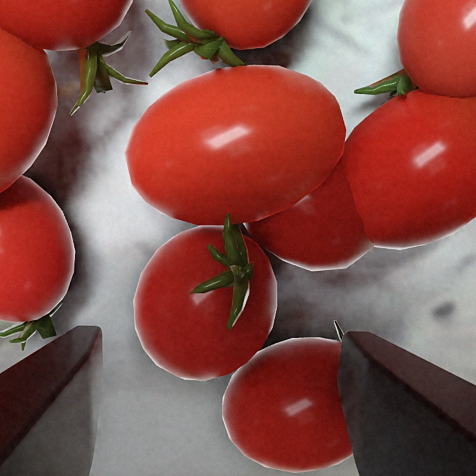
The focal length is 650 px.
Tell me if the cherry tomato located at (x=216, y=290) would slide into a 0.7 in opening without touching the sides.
no
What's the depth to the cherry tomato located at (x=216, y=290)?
11.1 cm
